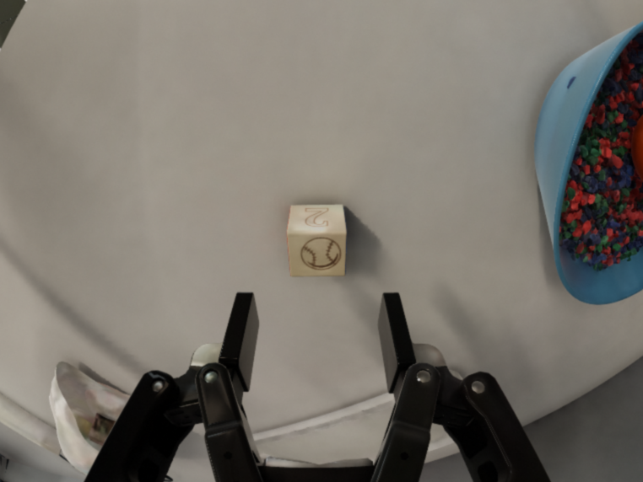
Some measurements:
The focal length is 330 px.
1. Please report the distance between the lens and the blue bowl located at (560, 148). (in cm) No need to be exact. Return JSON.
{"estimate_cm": 11}
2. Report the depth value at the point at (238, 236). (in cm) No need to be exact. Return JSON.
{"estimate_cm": 20}
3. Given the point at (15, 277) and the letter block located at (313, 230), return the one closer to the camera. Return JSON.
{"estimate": "letter block located at (313, 230)"}
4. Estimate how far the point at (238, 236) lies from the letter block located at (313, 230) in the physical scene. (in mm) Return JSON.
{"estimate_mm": 60}
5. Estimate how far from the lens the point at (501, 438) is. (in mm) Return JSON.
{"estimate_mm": 74}
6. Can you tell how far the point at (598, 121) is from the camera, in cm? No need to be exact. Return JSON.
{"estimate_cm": 11}
